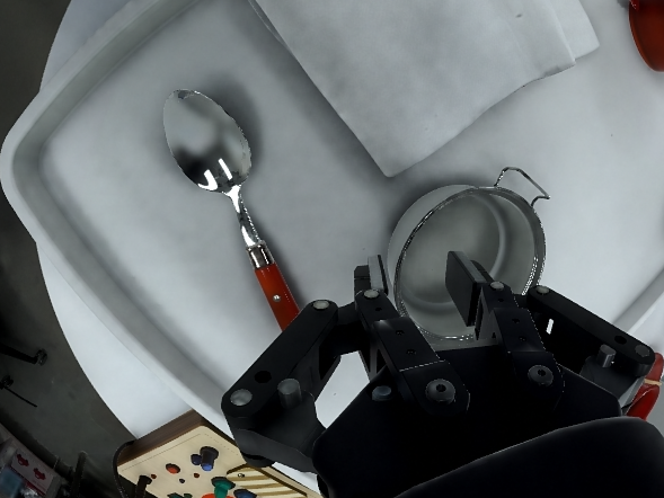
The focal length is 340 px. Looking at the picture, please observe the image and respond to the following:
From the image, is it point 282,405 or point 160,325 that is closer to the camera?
point 282,405

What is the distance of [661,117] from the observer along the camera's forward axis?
0.194 metres

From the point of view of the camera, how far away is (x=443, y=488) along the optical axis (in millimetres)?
36

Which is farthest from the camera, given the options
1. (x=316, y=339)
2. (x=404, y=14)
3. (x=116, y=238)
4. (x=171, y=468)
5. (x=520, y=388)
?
(x=171, y=468)

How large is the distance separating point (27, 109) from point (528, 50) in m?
0.288

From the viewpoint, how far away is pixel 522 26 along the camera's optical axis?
0.142m

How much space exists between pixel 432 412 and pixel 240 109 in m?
0.167

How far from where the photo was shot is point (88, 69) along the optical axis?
129 mm

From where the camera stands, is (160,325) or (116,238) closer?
(116,238)

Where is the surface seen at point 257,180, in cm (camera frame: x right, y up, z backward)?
(-4.1, 3.8, -18.2)

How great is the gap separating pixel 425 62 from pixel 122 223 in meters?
0.196

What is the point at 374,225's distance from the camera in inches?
7.84

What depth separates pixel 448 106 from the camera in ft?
0.517

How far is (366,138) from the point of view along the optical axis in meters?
0.165

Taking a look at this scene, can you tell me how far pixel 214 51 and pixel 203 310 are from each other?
0.515 feet

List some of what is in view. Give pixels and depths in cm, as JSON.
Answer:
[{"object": "red-handled utensil", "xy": [218, 168], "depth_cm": 17.5}, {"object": "desk chair", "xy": [2, 348], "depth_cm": 85.1}]

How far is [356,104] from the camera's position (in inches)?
6.13

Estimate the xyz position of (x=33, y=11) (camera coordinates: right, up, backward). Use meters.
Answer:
(-0.971, 0.763, -0.584)
